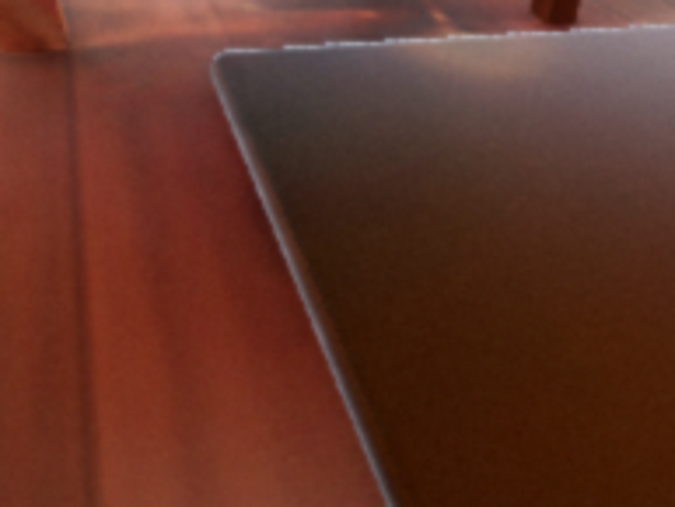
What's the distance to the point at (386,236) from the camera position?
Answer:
28.3 cm
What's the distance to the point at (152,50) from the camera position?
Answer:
48.7 cm
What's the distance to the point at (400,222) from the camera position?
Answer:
29.0 cm
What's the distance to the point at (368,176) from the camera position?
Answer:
31.9 cm
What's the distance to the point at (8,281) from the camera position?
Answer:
31.3 cm
